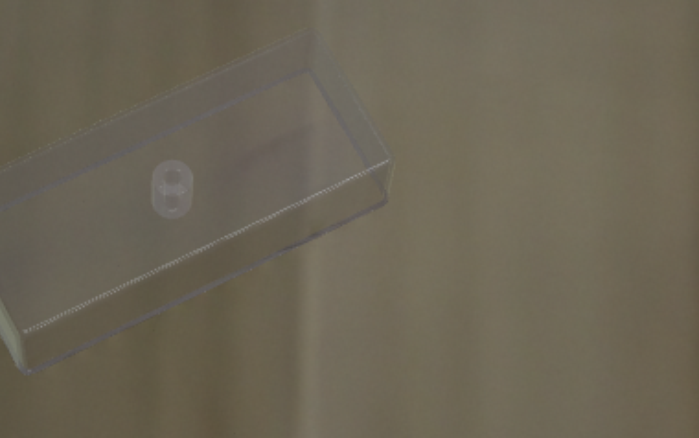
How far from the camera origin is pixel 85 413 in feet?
1.758

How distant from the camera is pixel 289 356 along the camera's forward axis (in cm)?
54.5

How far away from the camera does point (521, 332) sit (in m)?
0.551

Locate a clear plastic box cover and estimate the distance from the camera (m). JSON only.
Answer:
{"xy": [109, 197], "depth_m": 0.533}

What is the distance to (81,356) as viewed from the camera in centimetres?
54.1

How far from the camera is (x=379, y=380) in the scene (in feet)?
1.785

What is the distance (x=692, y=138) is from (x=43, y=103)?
0.150 m

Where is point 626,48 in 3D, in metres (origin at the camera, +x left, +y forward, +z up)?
(-0.065, 0.582, 0.040)

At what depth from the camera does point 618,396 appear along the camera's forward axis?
54.7 centimetres

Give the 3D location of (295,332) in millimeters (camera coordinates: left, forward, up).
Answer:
(12, 547, -25)

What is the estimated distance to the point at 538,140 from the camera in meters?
0.571

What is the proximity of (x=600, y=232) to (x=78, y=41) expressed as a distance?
0.419ft

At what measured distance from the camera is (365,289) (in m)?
0.552

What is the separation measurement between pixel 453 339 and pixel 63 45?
0.371ft
